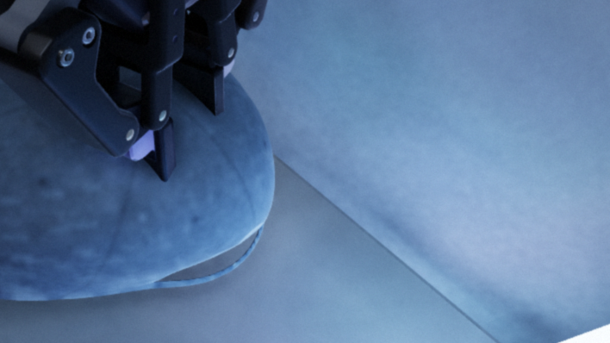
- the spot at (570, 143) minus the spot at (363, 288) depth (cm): -9.4
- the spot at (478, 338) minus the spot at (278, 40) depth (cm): 6.6
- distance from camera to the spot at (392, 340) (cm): 44.4
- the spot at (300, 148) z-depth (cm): 45.4
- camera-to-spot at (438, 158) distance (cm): 40.4
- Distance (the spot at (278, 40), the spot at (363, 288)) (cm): 15.4
